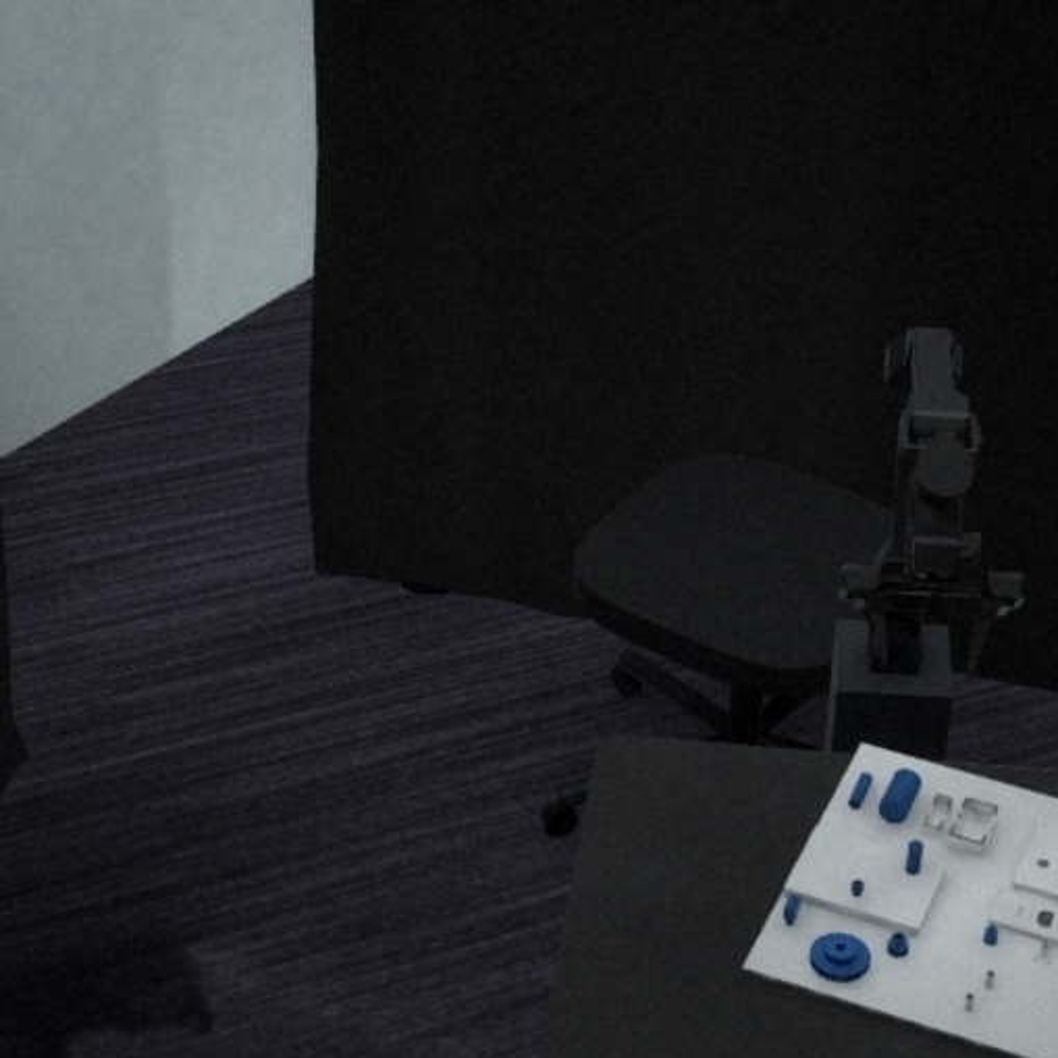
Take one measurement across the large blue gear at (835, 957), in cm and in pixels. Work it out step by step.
Actual size: about 6.4 cm
Edges: (809, 957), (870, 957)
Apparent size = 870 - 809 = 61 px
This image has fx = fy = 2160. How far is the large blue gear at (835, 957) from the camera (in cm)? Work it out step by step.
Distance from the camera = focal length * actual size / apparent size = 2160 * 6.4 / 61 = 226.6 cm
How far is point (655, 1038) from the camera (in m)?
2.136
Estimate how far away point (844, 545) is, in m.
3.277
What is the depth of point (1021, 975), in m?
2.224
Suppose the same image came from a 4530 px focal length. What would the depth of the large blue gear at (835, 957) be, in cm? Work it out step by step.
Distance from the camera = focal length * actual size / apparent size = 4530 * 6.4 / 61 = 475.3 cm
